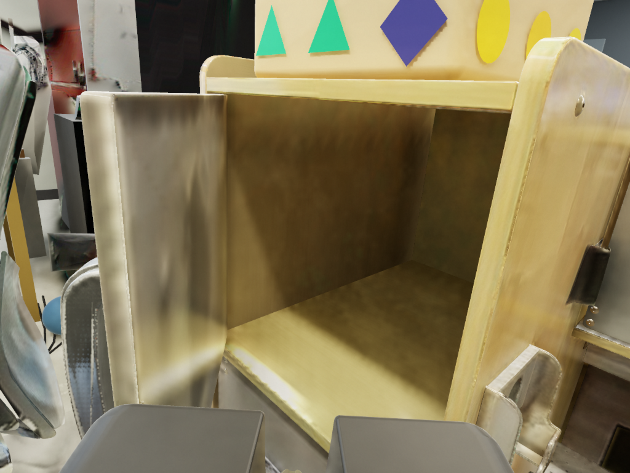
To line the gripper up with the door seen at (139, 319), it needs to move 5.3 cm to the left.
The vertical component of the spot at pixel (279, 189)'s offset from the gripper axis, in the wrist image, is 4.2 cm up.
The approach depth from the fingertips to the door seen at (139, 319) is about 1.5 cm.
In the gripper's forward direction, the gap from the tips to the spot at pixel (554, 366) measures 10.2 cm.
Distance from the fingertips to the spot at pixel (214, 315): 19.2 cm.
